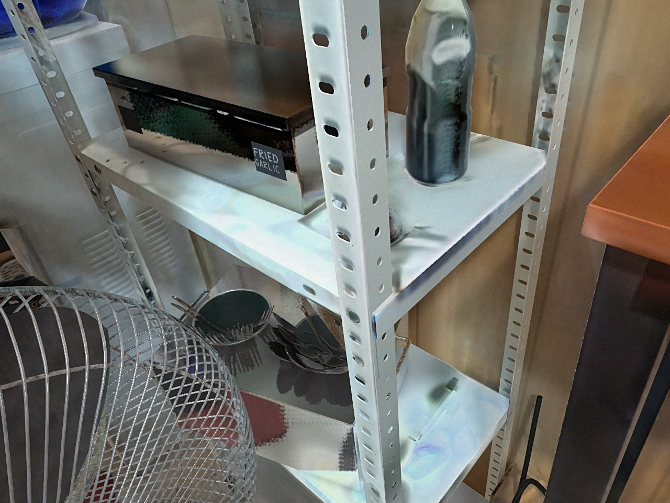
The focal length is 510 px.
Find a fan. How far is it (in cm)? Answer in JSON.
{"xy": [47, 438], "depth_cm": 24.9}
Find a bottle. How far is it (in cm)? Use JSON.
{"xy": [435, 146], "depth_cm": 47.1}
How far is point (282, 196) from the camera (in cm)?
48.3
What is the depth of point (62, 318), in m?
0.302
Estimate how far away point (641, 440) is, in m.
0.612
